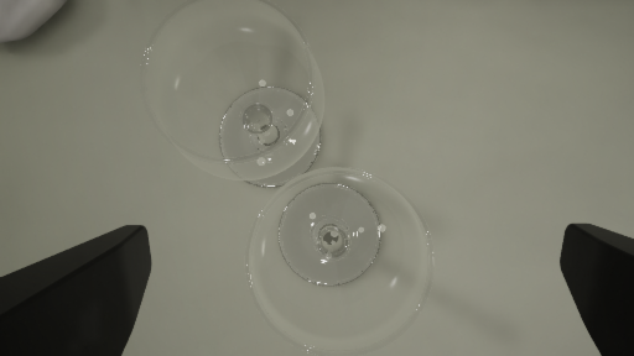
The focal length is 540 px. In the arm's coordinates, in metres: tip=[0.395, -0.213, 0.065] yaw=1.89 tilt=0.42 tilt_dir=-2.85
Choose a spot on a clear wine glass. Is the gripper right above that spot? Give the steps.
Clear wine glass: at (333, 242)
Going straight down, the gripper lands at: (336, 226)
Gap right in the image ≈ -0.001 m
Gap up in the image ≈ -0.006 m
Image right, in the arm's axes = (cos(yaw), sin(yaw)) = (cos(1.89), sin(1.89)) = (-0.314, 0.949)
Image up, in the arm's axes = (-sin(yaw), cos(yaw)) = (-0.949, -0.314)
Move = gap right × image right + gap up × image up = -0.001 × (-0.314, 0.949) + (-0.006) × (-0.949, -0.314) = (0.006, 0.001) m
New position = tip + move = (0.395, -0.213) + (0.006, 0.001) = (0.401, -0.212) m
Length of the move = √(0.006² + 0.001²) = 0.006 m
Lined up (within 0.02 m)? 0.006 < 0.02, so yes
